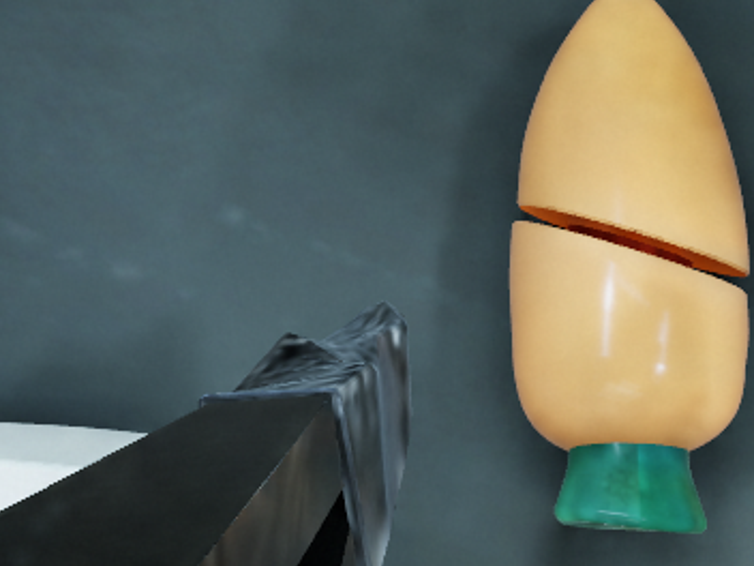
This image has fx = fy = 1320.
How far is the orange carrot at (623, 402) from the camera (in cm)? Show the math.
Actual size: about 3.9 cm
Edge pixels: (617, 529), (632, 240)
Size in pixels = sqrt((632 - 617)^2 + (529 - 240)^2) = 289 px
Distance = focal length * actual size / size in pixels = 1320 * 3.9 / 289 = 17.8 cm
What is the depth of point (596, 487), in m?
0.18
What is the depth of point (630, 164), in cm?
18.5
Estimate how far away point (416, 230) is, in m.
0.22
